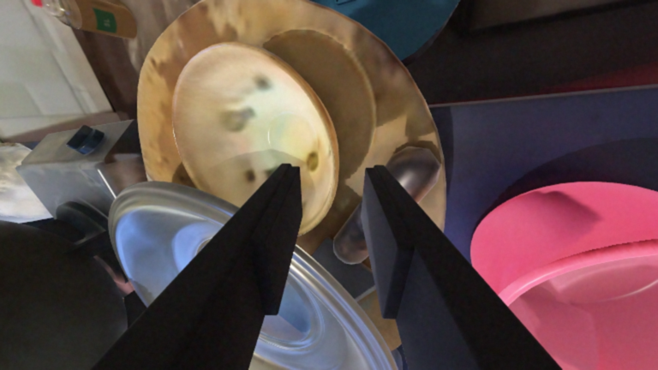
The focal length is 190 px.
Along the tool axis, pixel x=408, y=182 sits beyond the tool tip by 2 in.
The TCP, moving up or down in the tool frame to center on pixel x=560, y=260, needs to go 2 in down.
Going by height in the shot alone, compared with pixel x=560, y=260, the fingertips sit higher.
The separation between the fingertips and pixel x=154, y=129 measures 10 in.
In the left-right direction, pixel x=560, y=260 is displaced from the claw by 5 in to the right.
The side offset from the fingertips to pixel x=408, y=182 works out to 2 in to the right.
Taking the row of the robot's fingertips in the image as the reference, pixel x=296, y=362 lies below it.
